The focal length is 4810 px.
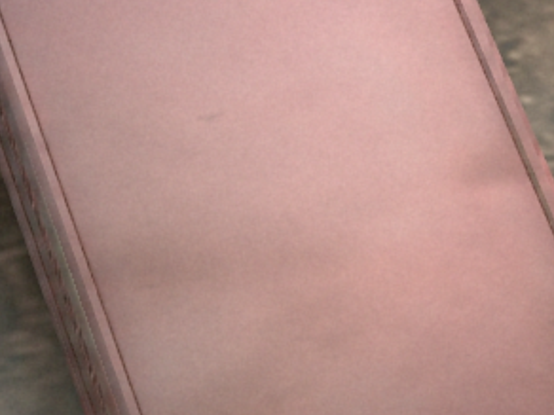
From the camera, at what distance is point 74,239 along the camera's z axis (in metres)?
0.832

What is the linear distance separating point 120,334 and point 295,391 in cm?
3.2

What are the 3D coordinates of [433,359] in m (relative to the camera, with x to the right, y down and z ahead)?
(0.027, 0.026, 0.821)

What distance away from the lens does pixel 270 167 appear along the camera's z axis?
845 millimetres

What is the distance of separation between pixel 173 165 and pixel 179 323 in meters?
0.035

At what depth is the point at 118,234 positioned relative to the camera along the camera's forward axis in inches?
32.84

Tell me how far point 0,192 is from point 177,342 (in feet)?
0.219

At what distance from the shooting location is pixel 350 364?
32.23 inches

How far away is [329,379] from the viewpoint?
0.816 meters

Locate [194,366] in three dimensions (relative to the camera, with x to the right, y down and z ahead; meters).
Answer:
(-0.014, 0.027, 0.817)

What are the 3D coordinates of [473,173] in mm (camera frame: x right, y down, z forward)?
(35, -6, 848)

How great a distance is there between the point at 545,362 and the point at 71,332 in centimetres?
8.4

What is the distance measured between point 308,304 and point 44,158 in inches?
2.17

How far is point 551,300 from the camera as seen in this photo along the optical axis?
0.832m

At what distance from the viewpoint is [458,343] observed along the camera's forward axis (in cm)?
82.3

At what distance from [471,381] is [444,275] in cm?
2.3

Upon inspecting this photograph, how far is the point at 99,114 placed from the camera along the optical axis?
0.851 metres

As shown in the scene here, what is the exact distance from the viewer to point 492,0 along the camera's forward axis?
35.84 inches
